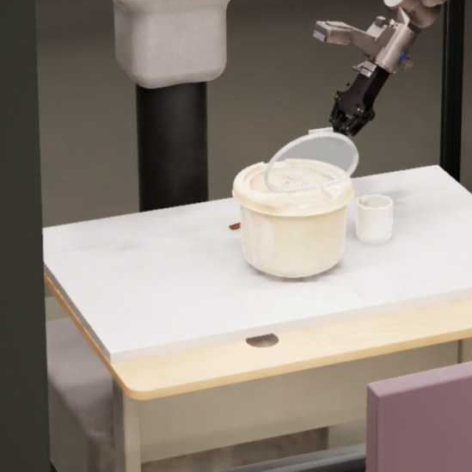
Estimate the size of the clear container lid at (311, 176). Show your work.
Actual size ≈ 19.8 cm
Edge pixels: (254, 211), (356, 150)
Size in pixels = sqrt((356 - 254)^2 + (211 - 150)^2) = 119 px
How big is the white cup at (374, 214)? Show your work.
Actual size ≈ 9.0 cm
Edge pixels: (374, 194), (374, 243)
Size in pixels = 243 - 194 = 49 px
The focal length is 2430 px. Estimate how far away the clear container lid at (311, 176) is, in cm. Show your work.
Depth = focal length * actual size / size in pixels = 2430 * 19.8 / 119 = 404.3 cm
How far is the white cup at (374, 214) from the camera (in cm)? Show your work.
Depth = focal length * actual size / size in pixels = 2430 * 9.0 / 49 = 446.3 cm
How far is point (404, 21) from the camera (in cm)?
405.9
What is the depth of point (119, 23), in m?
4.346
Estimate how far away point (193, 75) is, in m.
4.345
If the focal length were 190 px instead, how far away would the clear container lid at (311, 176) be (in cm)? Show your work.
Depth = focal length * actual size / size in pixels = 190 * 19.8 / 119 = 31.6 cm
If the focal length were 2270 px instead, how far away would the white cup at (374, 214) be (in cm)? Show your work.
Depth = focal length * actual size / size in pixels = 2270 * 9.0 / 49 = 416.9 cm
